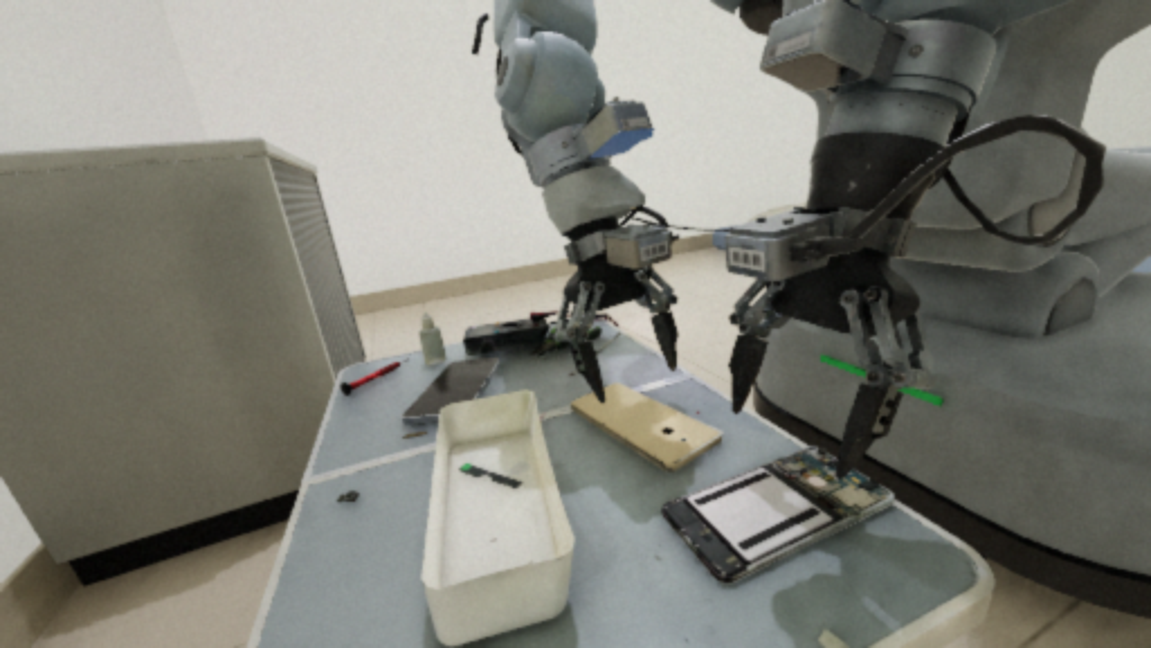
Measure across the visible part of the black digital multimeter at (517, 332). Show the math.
Actual size ≈ 13.1 cm
Opposite edges: (463, 342), (550, 327)
Apparent size = √((550 - 463)² + (342 - 327)²) = 88 px
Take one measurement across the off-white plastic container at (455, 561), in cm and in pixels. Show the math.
Actual size ≈ 8.9 cm
Opposite edges: (427, 531), (561, 497)
Apparent size = √((561 - 427)² + (531 - 497)²) = 138 px
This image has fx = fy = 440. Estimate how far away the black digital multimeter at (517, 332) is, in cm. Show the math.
Distance = focal length × actual size / apparent size = 440 × 13.1 / 88 = 65.5 cm
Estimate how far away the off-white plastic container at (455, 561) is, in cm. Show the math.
Distance = focal length × actual size / apparent size = 440 × 8.9 / 138 = 28.4 cm
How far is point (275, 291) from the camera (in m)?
0.650
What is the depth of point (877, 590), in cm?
25.2
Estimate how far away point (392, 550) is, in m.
0.318
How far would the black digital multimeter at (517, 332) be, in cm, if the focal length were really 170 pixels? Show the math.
Distance = focal length × actual size / apparent size = 170 × 13.1 / 88 = 25.3 cm
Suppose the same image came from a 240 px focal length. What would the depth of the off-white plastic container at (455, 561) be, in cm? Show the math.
Distance = focal length × actual size / apparent size = 240 × 8.9 / 138 = 15.5 cm
